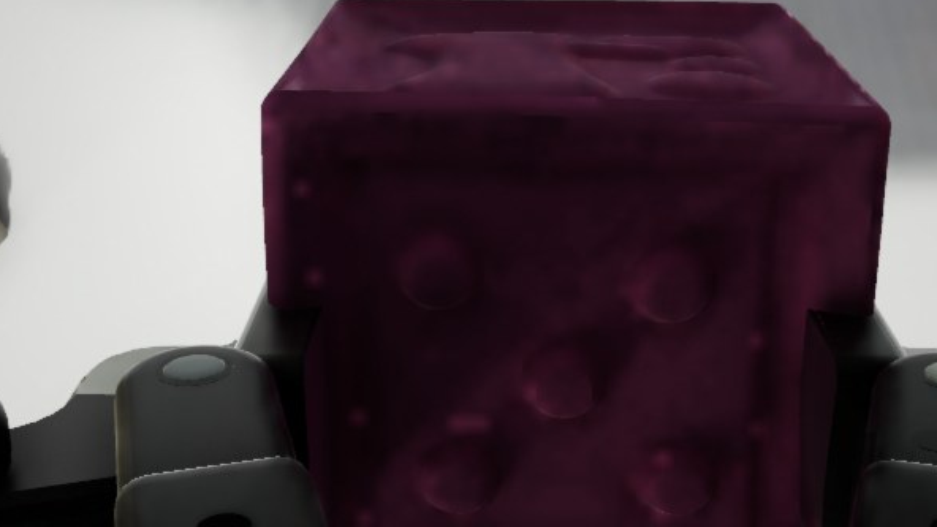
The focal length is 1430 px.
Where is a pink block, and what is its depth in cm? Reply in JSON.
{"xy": [551, 367], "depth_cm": 12.9}
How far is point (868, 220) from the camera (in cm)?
12.4
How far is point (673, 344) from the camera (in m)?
0.13
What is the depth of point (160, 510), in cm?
8.2
